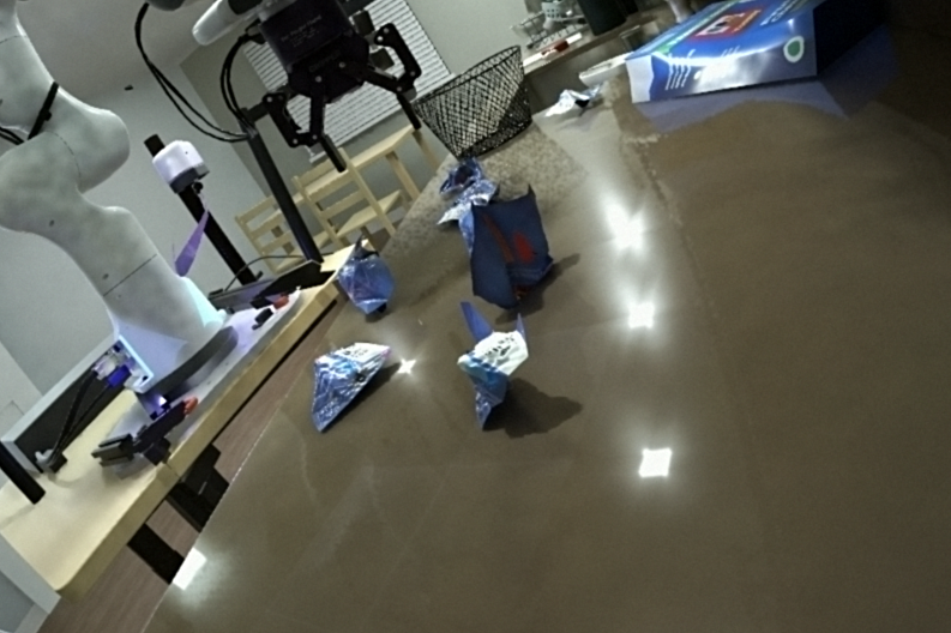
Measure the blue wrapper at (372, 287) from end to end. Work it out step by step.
True size ≈ 5.3 cm
Opposite edges: (350, 255), (386, 306)
Size in pixels = √((386 - 350)² + (306 - 255)²) = 62 px
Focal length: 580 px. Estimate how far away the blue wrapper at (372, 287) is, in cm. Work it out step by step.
Distance from the camera = focal length · true size / size in pixels = 580 · 5.3 / 62 = 49.6 cm
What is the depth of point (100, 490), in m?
0.65
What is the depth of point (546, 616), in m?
0.16
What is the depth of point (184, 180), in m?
0.95
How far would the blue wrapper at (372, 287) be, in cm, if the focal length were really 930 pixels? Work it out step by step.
Distance from the camera = focal length · true size / size in pixels = 930 · 5.3 / 62 = 79.5 cm
